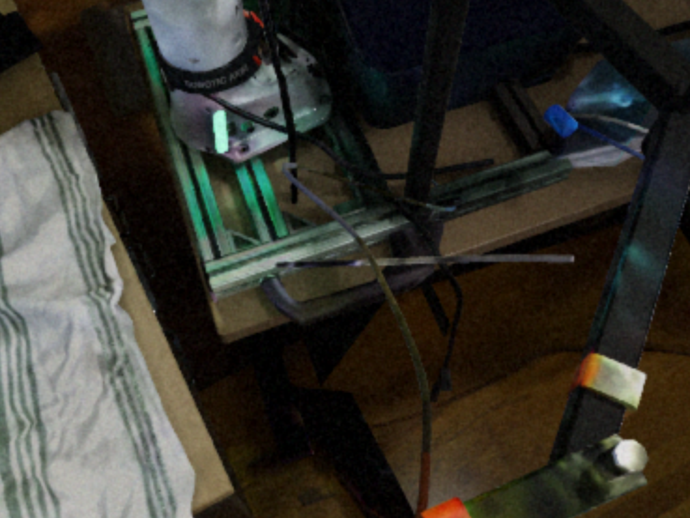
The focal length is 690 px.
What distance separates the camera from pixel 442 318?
1.55 metres

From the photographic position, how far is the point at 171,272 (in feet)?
6.03

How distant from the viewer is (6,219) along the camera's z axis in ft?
2.77

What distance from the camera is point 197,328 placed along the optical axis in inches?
69.54

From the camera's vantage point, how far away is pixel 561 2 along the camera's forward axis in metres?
0.46

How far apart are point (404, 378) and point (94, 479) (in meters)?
1.08

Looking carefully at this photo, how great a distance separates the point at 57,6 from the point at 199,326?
1311mm

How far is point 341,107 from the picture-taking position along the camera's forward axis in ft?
3.17

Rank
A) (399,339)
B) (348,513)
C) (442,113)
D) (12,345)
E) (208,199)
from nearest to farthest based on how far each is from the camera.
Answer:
1. (442,113)
2. (12,345)
3. (208,199)
4. (348,513)
5. (399,339)

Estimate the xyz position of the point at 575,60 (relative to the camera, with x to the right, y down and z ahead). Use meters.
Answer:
(0.335, -0.290, 1.039)

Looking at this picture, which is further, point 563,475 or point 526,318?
point 526,318

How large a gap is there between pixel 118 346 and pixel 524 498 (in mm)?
584

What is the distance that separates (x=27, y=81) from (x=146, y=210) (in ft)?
3.23

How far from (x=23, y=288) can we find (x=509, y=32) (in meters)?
0.66

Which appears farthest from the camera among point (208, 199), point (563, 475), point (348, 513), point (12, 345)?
point (348, 513)

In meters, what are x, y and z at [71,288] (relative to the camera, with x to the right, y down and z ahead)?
(-0.319, 0.035, 0.791)

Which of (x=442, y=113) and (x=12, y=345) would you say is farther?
(x=12, y=345)

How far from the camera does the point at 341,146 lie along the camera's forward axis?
936mm

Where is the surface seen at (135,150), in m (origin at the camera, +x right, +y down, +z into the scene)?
(-0.623, -0.323, 2.020)

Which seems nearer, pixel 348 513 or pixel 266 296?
pixel 266 296

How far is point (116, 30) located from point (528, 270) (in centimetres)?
150.7

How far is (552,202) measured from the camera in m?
0.93

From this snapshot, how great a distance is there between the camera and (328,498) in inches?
62.27
